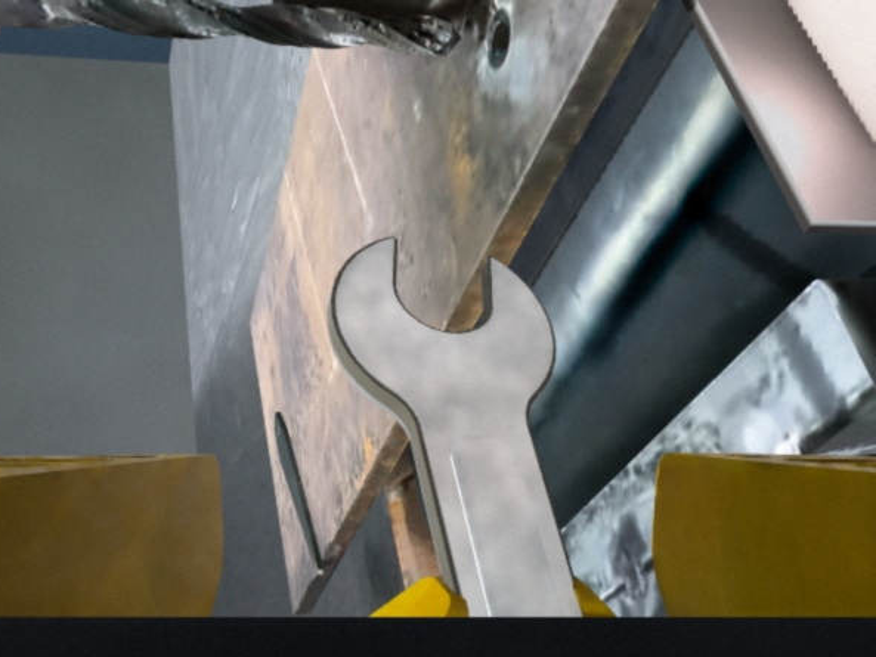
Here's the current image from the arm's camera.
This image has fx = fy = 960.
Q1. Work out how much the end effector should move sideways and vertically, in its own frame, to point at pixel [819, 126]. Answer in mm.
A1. Move 103 millimetres right and 33 millimetres up.

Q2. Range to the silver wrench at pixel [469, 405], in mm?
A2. The silver wrench sits about 202 millimetres away.

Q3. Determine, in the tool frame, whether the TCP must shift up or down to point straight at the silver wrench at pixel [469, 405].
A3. Move down.

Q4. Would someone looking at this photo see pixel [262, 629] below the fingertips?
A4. Yes.

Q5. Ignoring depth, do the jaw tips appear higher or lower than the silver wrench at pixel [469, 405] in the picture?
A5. The jaw tips are lower in the picture.

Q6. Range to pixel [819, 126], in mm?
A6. Pixel [819, 126] sits about 248 millimetres away.

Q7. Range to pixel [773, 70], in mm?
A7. Pixel [773, 70] sits about 256 millimetres away.

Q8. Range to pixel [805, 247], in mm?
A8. Pixel [805, 247] sits about 268 millimetres away.

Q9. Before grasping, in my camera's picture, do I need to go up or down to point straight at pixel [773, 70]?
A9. The answer is up.

